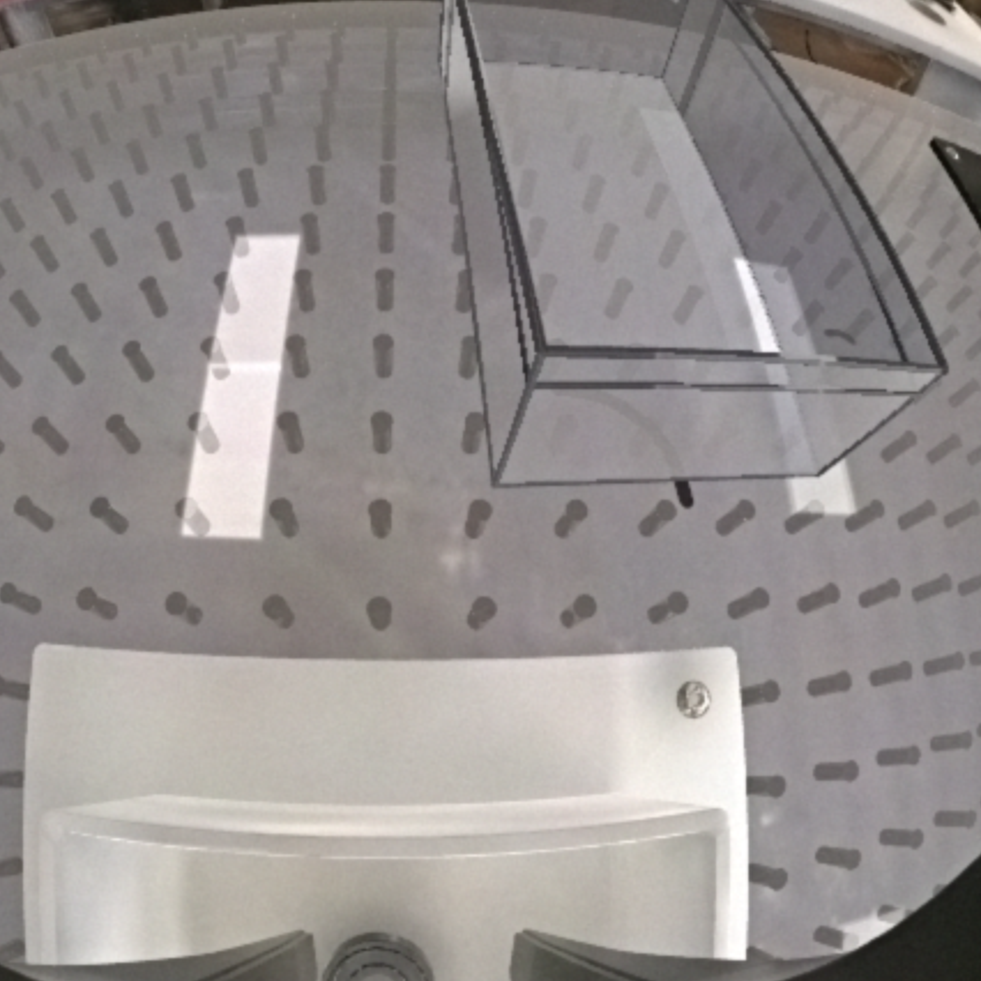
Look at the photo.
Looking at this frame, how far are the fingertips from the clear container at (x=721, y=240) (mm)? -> 223 mm in a straight line.
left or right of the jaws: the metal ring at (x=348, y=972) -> Should be left.
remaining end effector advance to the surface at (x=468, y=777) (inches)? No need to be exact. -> Close to 2 in.
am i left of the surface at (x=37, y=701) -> No.
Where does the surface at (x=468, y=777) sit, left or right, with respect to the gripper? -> right
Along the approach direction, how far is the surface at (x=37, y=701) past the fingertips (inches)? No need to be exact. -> About 2 in, forward only.
